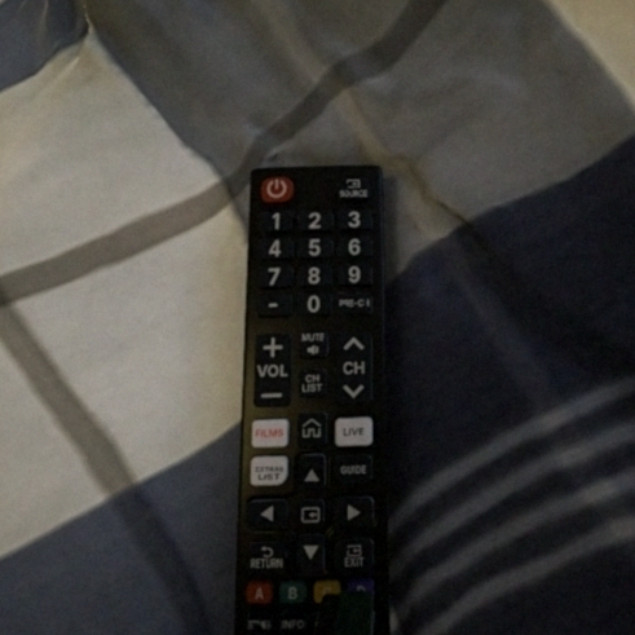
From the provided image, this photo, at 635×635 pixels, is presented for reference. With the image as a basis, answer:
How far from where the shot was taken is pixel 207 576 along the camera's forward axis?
0.137m

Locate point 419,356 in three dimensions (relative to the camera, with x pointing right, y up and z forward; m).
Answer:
(0.034, -0.012, 0.108)

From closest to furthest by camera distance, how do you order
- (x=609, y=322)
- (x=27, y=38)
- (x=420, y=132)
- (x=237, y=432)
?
(x=609, y=322), (x=420, y=132), (x=237, y=432), (x=27, y=38)

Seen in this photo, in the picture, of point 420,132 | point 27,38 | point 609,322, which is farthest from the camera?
point 27,38

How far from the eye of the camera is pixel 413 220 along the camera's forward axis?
115 mm

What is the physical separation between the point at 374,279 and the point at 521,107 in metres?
0.068

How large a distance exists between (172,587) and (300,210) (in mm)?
140

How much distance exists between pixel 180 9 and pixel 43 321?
0.389ft

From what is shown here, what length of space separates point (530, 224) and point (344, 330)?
0.062 metres

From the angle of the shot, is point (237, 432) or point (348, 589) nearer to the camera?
point (348, 589)

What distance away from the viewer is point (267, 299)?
0.365 feet

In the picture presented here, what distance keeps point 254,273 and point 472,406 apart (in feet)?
0.251

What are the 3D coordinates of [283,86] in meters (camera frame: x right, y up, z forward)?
(-0.009, 0.085, 0.140)

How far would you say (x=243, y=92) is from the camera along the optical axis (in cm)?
14.4

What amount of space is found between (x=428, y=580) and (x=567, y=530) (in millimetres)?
43

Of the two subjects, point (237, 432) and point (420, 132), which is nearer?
point (420, 132)

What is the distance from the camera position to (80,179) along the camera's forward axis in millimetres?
150

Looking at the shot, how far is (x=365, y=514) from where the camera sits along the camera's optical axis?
9.5 centimetres

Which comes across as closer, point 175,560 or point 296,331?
point 296,331

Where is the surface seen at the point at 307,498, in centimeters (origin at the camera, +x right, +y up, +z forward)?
(-0.1, -5.0, 10.1)

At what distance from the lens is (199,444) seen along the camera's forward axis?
0.473 feet

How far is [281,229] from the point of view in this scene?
11.4 cm

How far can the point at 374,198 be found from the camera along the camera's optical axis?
11.1 cm
